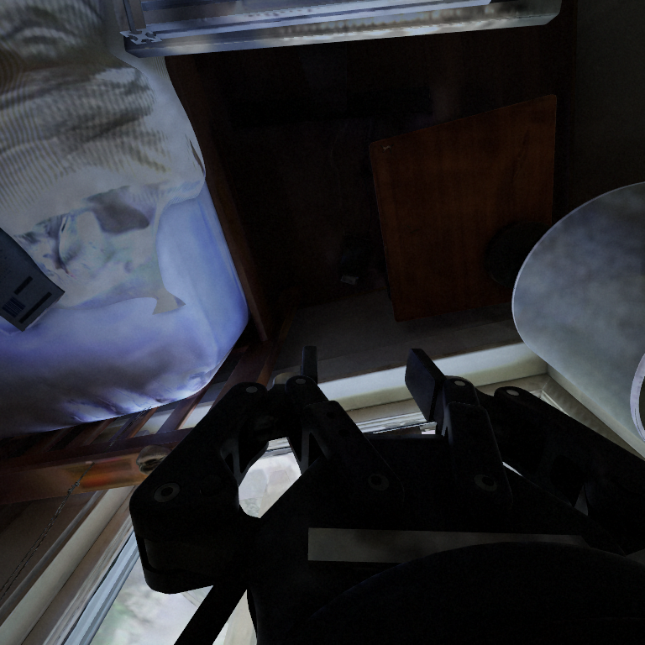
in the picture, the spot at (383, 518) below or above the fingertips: Below.
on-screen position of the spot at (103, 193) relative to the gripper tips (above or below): Above.
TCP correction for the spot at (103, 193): Left 29.4 cm; up 10.6 cm.
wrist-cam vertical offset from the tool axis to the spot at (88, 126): Up 18.0 cm.
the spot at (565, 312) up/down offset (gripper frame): Down 2.8 cm.
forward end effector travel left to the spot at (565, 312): 17.9 cm.
